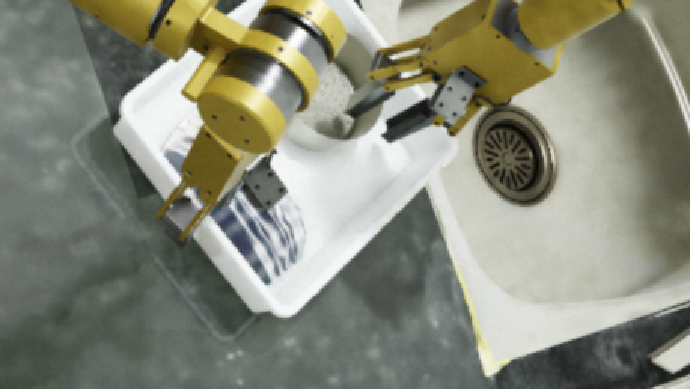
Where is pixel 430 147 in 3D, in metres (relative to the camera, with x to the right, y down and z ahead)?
(0.082, -0.046, 1.963)

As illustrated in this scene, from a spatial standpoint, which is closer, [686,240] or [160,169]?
[160,169]

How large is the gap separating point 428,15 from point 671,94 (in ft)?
1.187

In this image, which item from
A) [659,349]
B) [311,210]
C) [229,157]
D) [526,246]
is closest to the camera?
[229,157]

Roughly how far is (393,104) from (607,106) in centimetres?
52.9

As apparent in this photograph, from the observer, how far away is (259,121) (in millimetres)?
1358

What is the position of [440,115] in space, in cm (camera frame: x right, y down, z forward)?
(8.5, -7.0, 180.3)

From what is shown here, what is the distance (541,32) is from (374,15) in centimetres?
35.0

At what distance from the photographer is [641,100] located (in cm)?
244.4

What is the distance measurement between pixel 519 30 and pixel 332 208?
11.50 inches

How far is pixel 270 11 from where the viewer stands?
1408 mm

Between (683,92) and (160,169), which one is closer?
(160,169)

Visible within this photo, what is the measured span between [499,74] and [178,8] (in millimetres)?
465

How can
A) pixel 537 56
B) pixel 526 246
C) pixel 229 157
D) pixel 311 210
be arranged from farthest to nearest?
pixel 526 246 > pixel 311 210 > pixel 537 56 > pixel 229 157

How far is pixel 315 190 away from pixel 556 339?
306 millimetres

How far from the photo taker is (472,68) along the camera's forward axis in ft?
5.820

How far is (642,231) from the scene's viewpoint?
2.381 metres

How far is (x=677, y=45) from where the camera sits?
2.464 metres

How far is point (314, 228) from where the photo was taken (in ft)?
6.200

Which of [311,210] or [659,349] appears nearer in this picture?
[311,210]

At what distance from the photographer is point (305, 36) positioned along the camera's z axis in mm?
1385

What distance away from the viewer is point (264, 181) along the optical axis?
1.630m

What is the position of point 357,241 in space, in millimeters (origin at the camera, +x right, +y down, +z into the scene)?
(12, 43, 1846)
